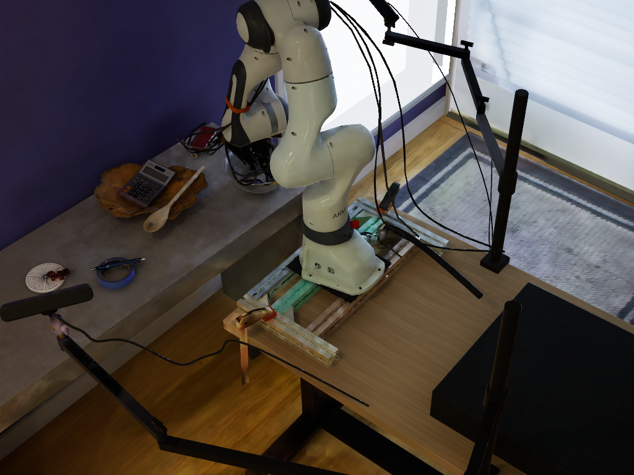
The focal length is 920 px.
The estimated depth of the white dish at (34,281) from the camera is 2.42 meters.
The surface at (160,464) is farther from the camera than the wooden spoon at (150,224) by 0.40 meters.
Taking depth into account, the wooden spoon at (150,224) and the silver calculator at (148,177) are 0.22 meters apart.
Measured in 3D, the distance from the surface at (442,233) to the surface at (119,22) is 1.04 meters.
